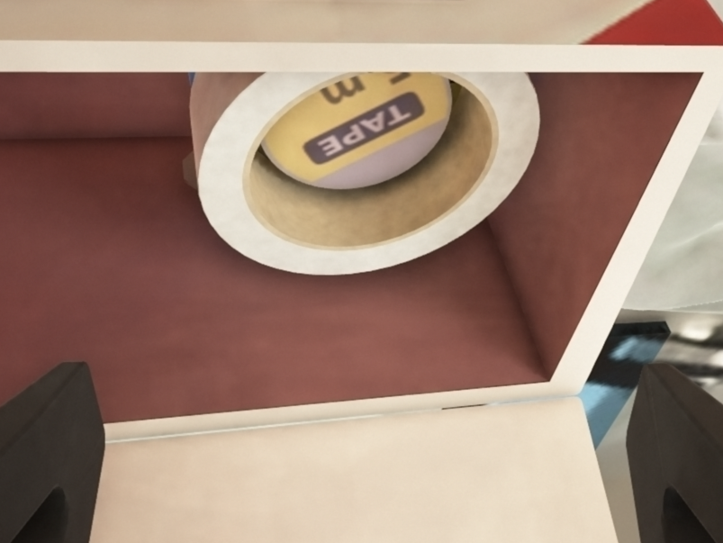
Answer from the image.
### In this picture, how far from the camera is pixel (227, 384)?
17.2 centimeters

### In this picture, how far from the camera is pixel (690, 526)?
10.0 centimeters

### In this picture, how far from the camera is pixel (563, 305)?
17.4 centimeters

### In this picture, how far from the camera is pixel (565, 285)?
17.3 centimeters

